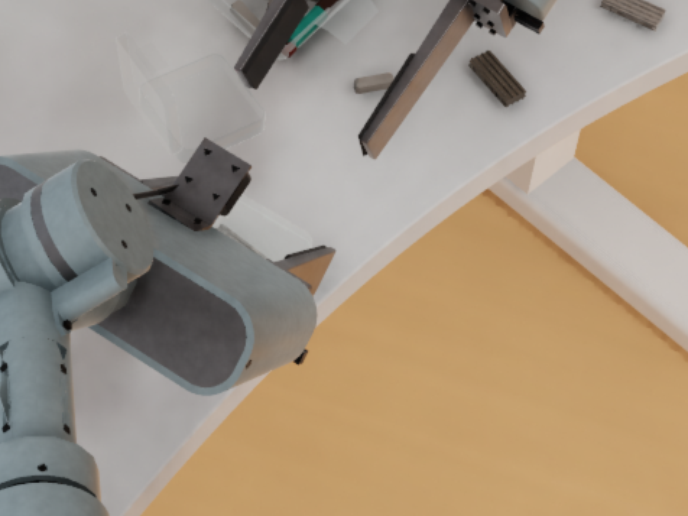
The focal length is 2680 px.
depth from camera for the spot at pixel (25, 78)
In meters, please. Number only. 1.45
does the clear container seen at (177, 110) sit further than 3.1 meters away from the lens no
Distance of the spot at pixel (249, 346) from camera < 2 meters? yes
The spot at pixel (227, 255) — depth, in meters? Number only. 1.24
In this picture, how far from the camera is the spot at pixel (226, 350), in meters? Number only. 1.18
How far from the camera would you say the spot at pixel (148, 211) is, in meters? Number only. 1.24
